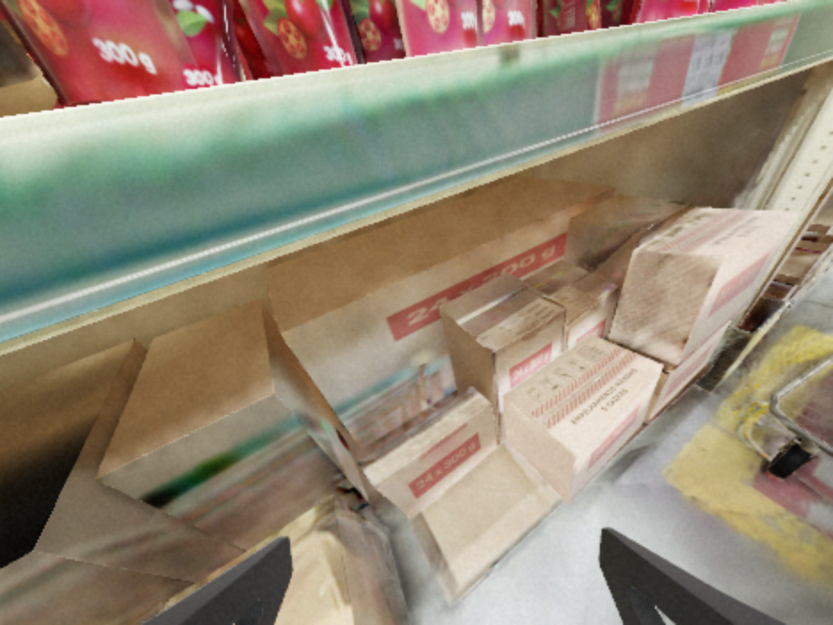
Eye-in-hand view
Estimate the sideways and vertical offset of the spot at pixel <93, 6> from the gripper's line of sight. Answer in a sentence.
Jog 21.0 cm left and 25.3 cm up.
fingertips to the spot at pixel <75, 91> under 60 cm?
yes
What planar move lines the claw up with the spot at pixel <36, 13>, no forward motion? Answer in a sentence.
That's 24.2 cm left and 24.6 cm up.
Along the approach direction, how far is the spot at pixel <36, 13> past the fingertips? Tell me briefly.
Estimated 12.4 cm.
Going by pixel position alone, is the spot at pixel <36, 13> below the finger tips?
No.
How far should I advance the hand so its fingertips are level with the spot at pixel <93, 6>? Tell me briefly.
12.6 cm from the fingertips.
